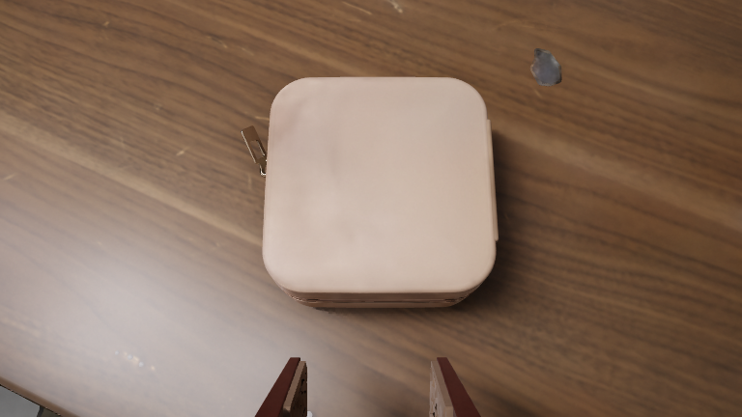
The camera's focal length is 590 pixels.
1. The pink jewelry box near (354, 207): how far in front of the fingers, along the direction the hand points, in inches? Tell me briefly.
About 2 in.
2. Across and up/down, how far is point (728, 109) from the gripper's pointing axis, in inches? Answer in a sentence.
The in-plane displacement from the gripper axis to point (728, 109) amounts to 8 in right and 4 in up.
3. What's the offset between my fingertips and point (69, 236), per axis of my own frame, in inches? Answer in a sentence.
Head 6 in left, 2 in up and 4 in forward.
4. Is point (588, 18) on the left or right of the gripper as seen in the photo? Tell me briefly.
Hmm, right.
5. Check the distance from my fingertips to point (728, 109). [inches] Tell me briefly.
Looks like 10 in.
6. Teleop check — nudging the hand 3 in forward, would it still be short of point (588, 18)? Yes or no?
Yes.
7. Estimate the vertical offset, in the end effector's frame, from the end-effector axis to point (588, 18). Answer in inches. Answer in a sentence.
The TCP, moving up or down in the tool frame to center on point (588, 18), needs to go 6 in up.
